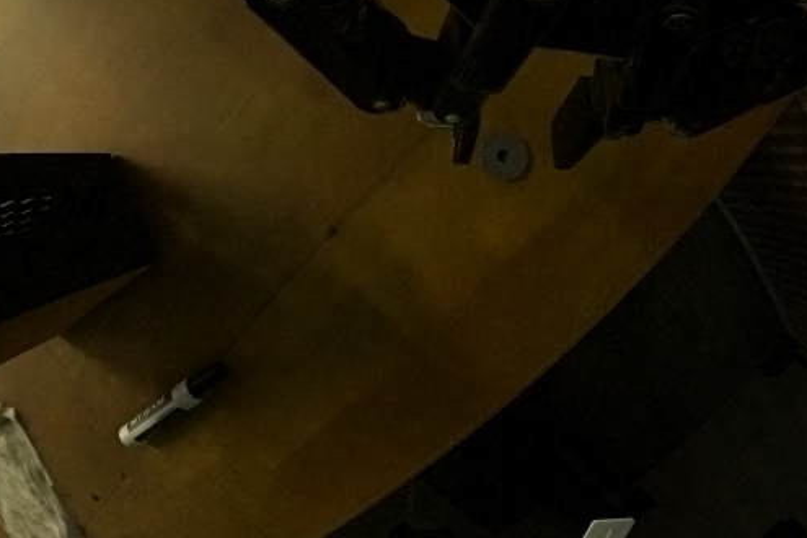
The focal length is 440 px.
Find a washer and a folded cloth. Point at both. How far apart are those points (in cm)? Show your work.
Washer: at (489, 154), depth ≈ 22.0 cm
Folded cloth: at (10, 449), depth ≈ 26.8 cm
Difference in the image plane ≈ 51.5 cm
Depth difference = 26.8 − 22.0 = 4.8 cm
Total distance = √(difference in the image plane² + depth difference²) = √(51.5² + 4.8²) = 51.7 cm
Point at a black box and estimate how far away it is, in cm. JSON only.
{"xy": [90, 263], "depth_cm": 17.9}
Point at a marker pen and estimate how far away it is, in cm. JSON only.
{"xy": [147, 427], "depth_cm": 24.2}
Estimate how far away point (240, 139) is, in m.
0.224
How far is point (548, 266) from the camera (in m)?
0.232
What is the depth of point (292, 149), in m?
0.225
